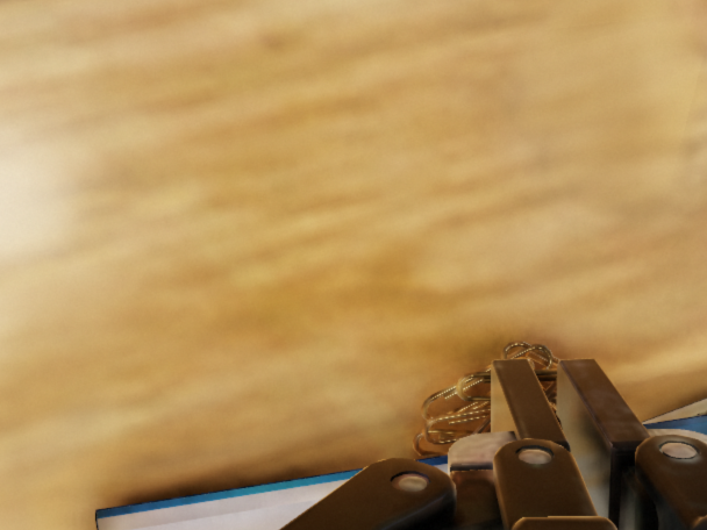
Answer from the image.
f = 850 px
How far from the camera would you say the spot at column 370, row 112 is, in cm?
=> 15.5
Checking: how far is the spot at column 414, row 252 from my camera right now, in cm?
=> 16.6
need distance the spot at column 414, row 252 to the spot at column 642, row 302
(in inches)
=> 2.2
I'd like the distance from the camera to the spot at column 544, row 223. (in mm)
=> 172
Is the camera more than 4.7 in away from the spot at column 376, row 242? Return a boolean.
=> True
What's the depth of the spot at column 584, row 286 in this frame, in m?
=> 0.179
